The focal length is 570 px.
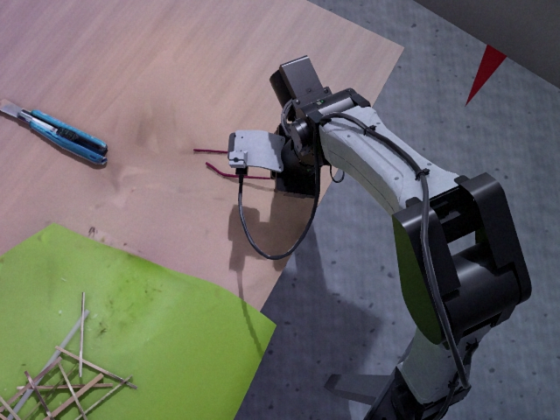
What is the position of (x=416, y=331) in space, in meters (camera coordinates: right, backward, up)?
(0.143, -0.593, -0.127)

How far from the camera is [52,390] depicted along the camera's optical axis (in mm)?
789

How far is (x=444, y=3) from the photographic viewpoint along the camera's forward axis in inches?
73.58

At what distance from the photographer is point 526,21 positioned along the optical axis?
1728 millimetres

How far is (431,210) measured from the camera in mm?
454

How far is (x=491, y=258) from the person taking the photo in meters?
0.481

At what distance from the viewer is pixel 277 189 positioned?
77.9 centimetres

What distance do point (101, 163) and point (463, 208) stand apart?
604mm

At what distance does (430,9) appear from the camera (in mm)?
1927

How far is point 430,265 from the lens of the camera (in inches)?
16.24

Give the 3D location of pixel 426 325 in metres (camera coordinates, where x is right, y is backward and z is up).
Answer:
(0.128, -0.493, -0.101)

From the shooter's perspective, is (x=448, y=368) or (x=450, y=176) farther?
(x=448, y=368)

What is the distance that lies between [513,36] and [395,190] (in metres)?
1.558

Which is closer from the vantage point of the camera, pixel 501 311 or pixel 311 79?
pixel 501 311

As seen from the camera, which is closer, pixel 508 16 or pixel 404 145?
pixel 404 145

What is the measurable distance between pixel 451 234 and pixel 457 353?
0.372ft

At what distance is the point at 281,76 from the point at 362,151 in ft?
0.691

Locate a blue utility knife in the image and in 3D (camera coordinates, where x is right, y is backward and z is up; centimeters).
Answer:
(58, 130), at (-35.0, -89.3, 12.5)
